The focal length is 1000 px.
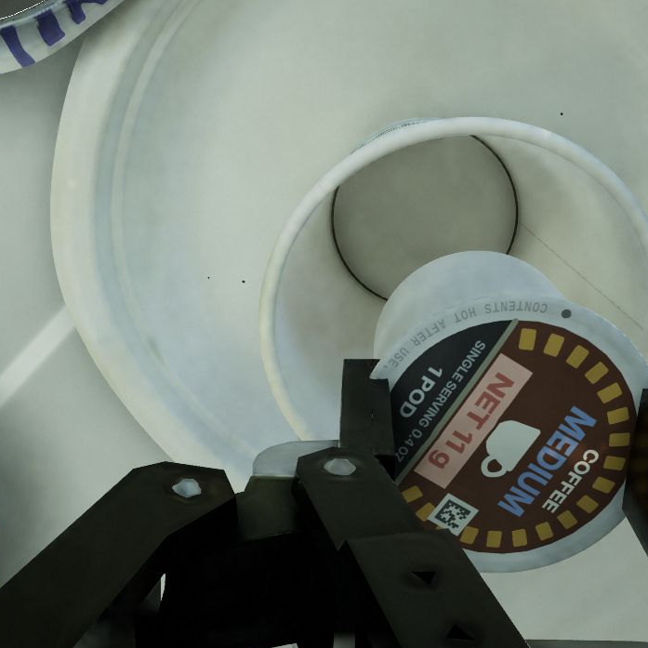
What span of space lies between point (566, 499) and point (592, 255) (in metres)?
0.10

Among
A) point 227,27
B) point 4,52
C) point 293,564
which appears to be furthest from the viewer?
point 227,27

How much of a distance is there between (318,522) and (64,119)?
0.21 meters

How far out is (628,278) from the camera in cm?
22.7

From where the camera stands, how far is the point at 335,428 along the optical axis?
0.23 m

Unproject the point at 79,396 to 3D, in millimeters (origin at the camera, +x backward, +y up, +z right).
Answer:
(-348, -25, -85)

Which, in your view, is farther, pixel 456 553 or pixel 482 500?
pixel 482 500

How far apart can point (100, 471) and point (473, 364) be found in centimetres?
23.2

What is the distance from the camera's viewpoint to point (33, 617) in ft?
0.31

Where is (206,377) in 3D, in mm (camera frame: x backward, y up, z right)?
(-333, -18, -39)

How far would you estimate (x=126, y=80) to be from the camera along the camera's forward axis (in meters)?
0.29

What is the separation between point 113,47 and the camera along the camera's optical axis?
0.29 m

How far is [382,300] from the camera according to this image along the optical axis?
0.32 m

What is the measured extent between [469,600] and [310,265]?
0.614 ft

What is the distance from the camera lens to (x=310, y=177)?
32.0 cm

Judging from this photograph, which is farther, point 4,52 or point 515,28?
point 515,28

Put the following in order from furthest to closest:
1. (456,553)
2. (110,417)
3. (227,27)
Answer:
(110,417), (227,27), (456,553)

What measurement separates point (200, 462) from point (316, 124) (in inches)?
4.52

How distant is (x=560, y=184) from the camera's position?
251 millimetres

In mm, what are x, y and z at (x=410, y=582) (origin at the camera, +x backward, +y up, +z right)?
(-93, -24, 8)

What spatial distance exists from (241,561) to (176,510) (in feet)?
0.03

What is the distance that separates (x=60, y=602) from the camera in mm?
95

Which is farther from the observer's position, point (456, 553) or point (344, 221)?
point (344, 221)
